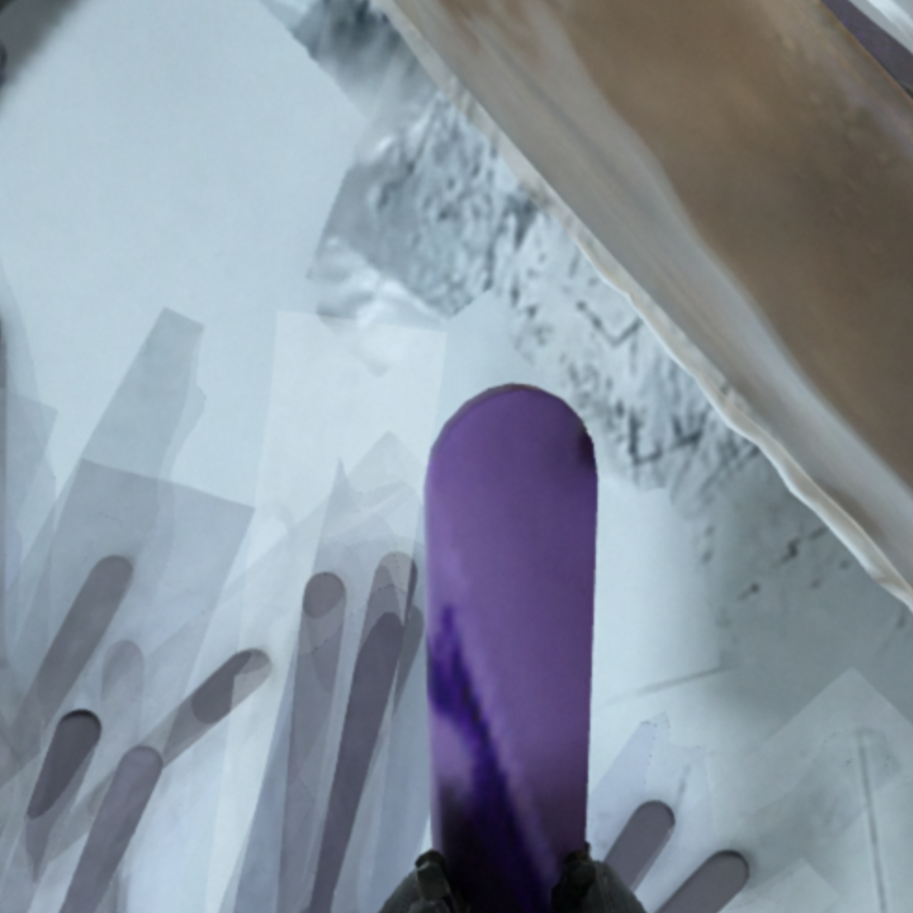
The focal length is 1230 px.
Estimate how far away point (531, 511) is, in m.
0.078
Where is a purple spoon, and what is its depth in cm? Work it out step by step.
Pixel: (518, 579)
Edges: (429, 726), (590, 726)
Span in pixels = 590 - 429 = 161 px
Actual span: about 1.1 cm
Distance = focal length * actual span / span in pixels = 1230 * 1.1 / 161 = 8.4 cm
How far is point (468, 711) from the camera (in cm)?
8.0
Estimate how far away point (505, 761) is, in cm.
8.1
